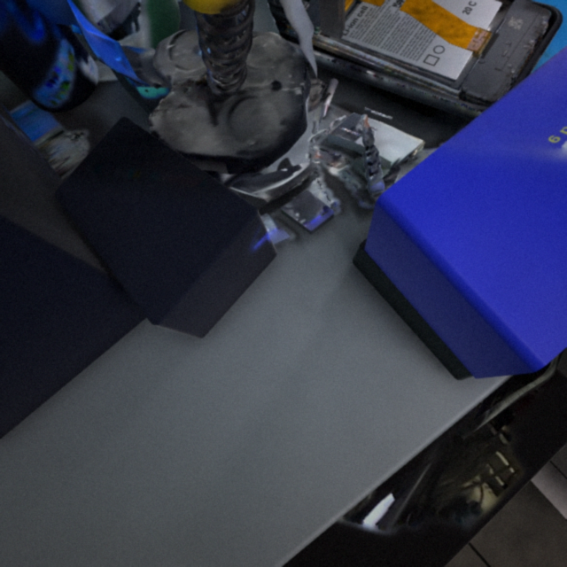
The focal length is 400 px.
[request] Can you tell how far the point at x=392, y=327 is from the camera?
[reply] Looks like 8.6 inches.
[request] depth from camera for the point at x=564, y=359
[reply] Roughly 24.4 inches from the viewpoint.
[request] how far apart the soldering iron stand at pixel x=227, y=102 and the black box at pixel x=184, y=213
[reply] I get 3.2 inches.
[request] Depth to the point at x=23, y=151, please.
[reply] Maybe 8.7 inches.
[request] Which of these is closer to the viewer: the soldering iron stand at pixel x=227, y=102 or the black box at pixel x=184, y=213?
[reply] The nearer one is the black box.
